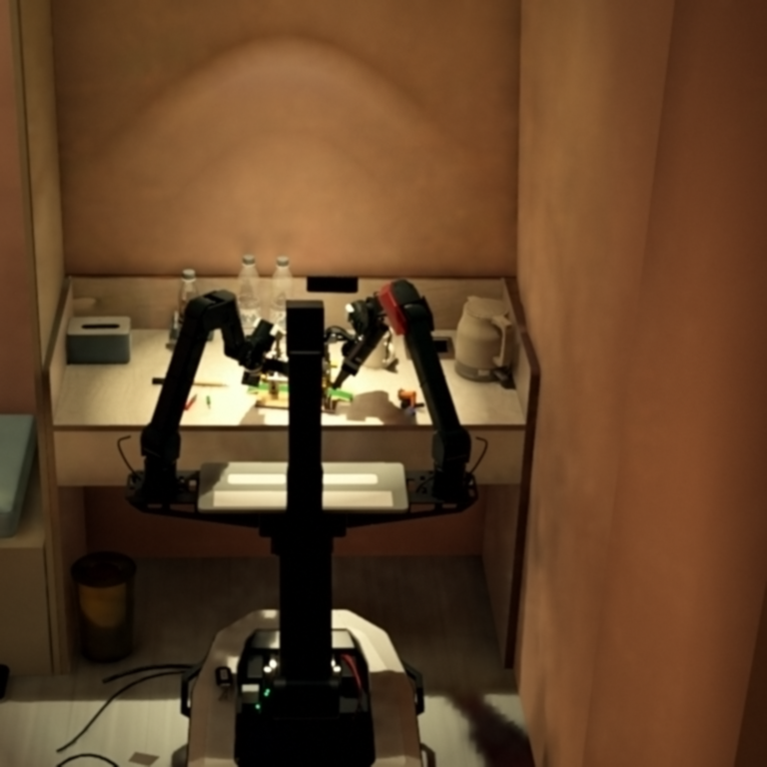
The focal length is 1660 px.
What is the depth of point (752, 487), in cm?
228.6
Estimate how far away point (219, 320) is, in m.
3.67
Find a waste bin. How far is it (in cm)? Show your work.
Location: (109, 642)
Endpoints: (103, 551), (103, 662)
Apparent size = 662 − 551 = 111 px
Physical size ≈ 29.3 cm
Depth = focal length × physical size ÷ apparent size = 1660 × 29.3 ÷ 111 = 438.2 cm
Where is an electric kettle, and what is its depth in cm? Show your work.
Location: (486, 356)
Endpoints: (479, 376), (491, 299)
Apparent size = √((491 − 479)² + (376 − 299)²) = 78 px
Physical size ≈ 20.1 cm
Depth = focal length × physical size ÷ apparent size = 1660 × 20.1 ÷ 78 = 427.8 cm
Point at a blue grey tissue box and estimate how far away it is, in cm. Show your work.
Location: (110, 350)
Endpoints: (66, 342), (130, 340)
Apparent size = √((130 − 66)² + (342 − 340)²) = 64 px
Physical size ≈ 16.1 cm
Depth = focal length × physical size ÷ apparent size = 1660 × 16.1 ÷ 64 = 417.6 cm
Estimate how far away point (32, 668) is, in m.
4.31
